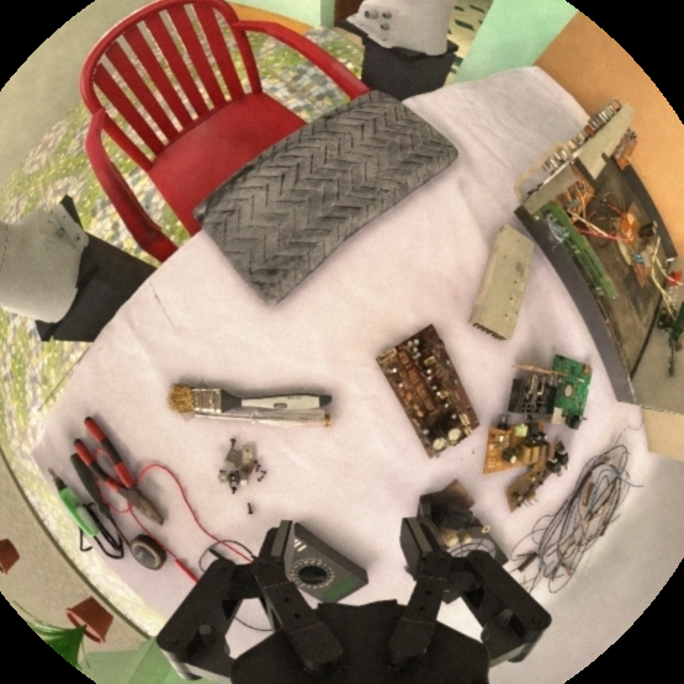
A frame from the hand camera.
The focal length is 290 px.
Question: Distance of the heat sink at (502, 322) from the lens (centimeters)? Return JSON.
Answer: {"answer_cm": 30.1}

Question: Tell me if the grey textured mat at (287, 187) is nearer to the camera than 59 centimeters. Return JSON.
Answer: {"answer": true}

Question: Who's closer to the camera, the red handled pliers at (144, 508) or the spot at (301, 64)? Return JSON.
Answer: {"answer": "red handled pliers at (144, 508)"}

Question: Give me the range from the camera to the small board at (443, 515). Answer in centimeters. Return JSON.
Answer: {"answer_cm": 29.1}

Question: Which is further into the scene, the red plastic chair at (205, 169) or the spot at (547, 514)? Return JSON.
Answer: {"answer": "red plastic chair at (205, 169)"}

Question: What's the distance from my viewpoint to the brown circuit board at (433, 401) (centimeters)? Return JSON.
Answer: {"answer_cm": 31.7}

